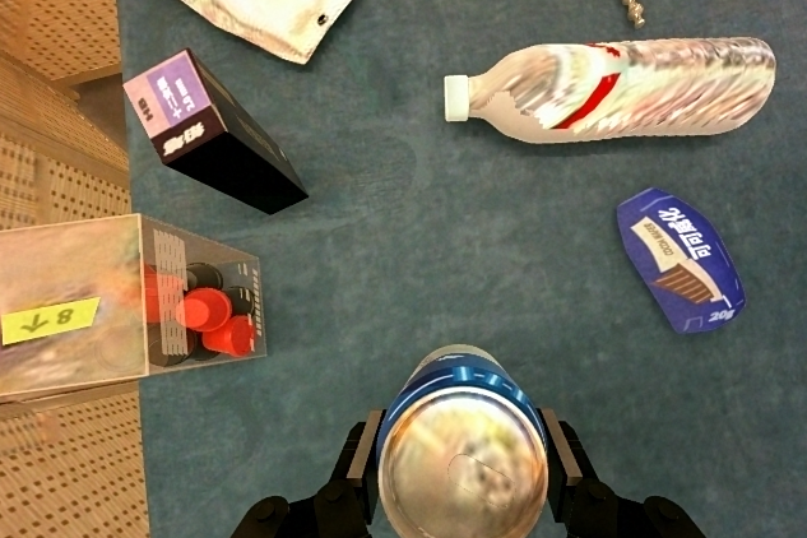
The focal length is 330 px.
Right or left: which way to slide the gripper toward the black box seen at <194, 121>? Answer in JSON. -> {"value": "left"}
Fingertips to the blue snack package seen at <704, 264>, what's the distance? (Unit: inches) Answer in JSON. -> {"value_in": 9.2}
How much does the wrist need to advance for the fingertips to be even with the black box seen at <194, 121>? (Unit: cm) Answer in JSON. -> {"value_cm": 7.6}
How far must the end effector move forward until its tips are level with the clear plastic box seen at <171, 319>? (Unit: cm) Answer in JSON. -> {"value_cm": 4.4}
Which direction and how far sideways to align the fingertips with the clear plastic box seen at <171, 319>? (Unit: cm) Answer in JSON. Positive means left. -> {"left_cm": 15.4}
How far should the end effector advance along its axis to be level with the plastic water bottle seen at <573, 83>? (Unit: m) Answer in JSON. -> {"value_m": 0.143}
